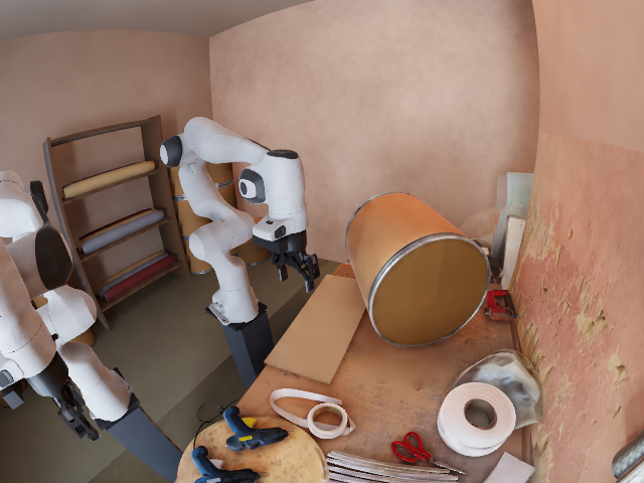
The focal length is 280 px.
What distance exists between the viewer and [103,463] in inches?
34.02

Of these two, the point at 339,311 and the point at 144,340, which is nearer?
the point at 339,311

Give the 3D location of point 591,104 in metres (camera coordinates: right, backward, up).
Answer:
(0.656, -0.385, 0.335)

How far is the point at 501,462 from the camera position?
41.6 centimetres

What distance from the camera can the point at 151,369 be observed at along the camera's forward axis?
161.8cm

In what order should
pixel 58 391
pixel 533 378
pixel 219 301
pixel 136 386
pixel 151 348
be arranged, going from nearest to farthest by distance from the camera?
pixel 58 391
pixel 533 378
pixel 219 301
pixel 136 386
pixel 151 348

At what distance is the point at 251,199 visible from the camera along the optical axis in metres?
0.612

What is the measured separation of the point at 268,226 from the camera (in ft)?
1.897

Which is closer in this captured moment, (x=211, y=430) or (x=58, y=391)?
(x=58, y=391)

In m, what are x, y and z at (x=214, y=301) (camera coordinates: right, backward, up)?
(-0.425, -1.028, -0.237)

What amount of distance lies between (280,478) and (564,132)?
1195 mm

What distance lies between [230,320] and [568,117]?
132.2 cm

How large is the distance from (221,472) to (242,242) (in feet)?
2.306

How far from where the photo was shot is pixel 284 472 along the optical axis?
473 millimetres

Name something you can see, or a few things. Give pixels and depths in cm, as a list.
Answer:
- beige sheet [337,316]: 100.1 cm
- clear plastic bag [500,371]: 64.0 cm
- small white tape roll [323,432]: 56.4 cm
- orange-brown drum [392,232]: 77.8 cm
- blue glue gun [244,433]: 54.3 cm
- large white tape roll [454,426]: 51.4 cm

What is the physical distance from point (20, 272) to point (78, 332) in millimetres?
359

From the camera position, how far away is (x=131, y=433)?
1.897 ft

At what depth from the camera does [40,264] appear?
9.86 inches
